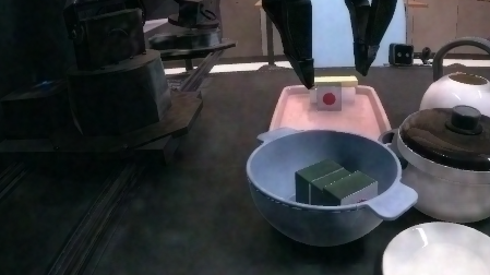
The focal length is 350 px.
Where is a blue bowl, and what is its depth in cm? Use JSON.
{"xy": [342, 147], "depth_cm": 32.1}
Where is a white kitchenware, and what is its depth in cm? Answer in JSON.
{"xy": [458, 90], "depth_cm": 38.3}
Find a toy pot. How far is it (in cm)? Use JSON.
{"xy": [445, 196], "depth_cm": 25.3}
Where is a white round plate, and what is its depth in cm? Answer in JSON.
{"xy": [447, 272], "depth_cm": 21.7}
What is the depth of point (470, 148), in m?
0.24
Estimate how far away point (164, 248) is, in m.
0.25
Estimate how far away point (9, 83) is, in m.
0.42
